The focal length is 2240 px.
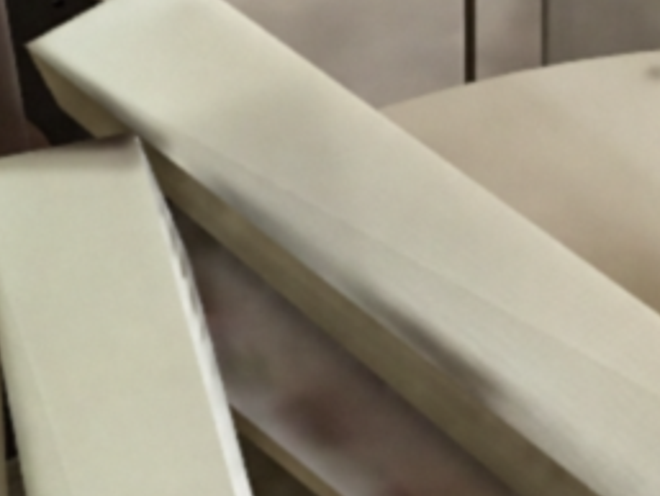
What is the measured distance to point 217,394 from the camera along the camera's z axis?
27.52 inches

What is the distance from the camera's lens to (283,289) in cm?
74.4

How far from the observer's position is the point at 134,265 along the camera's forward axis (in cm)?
70.1

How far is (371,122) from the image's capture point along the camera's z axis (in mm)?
756

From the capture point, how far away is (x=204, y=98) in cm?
76.8

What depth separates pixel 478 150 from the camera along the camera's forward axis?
0.820 meters

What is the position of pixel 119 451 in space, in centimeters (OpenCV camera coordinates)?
(-6.0, 5.8, 64.0)

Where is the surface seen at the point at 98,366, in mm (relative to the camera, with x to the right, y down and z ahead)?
(-68, 35, 667)

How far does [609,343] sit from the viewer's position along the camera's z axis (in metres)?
0.677

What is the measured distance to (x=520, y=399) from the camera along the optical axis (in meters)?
0.666

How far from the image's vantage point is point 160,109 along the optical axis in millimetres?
766
